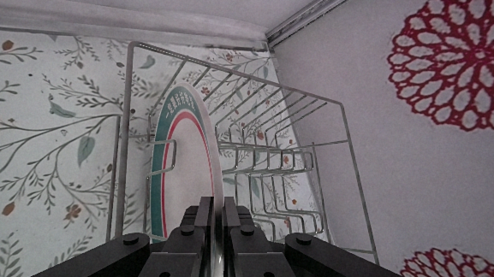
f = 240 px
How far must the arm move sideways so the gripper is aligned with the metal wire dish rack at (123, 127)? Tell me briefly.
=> That's 6 centimeters to the left.
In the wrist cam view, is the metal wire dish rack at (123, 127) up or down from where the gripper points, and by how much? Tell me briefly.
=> Move 5 centimeters up.
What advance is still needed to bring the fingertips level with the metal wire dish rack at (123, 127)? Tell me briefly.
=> That'd be 4 centimeters.
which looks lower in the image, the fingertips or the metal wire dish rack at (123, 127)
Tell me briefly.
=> In the image, the fingertips appear lower than the metal wire dish rack at (123, 127).
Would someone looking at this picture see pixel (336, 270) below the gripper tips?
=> Yes.
